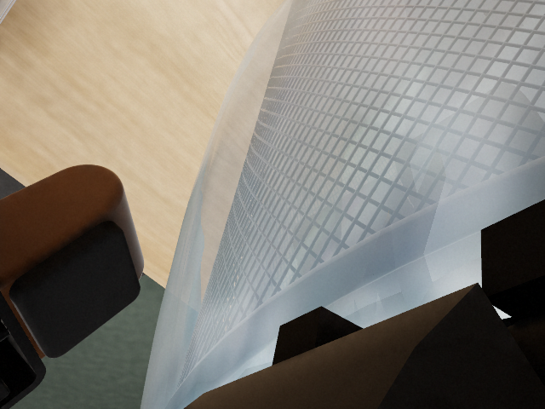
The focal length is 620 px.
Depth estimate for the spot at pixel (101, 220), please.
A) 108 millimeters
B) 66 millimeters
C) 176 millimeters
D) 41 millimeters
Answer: A
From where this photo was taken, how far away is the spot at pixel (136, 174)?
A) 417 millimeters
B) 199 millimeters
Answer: A
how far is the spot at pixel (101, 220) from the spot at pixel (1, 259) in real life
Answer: 17 millimeters
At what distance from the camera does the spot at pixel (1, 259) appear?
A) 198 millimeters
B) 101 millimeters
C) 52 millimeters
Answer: B
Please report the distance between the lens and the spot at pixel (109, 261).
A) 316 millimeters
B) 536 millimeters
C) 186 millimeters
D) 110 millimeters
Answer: D
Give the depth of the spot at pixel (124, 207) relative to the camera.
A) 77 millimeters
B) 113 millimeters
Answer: B
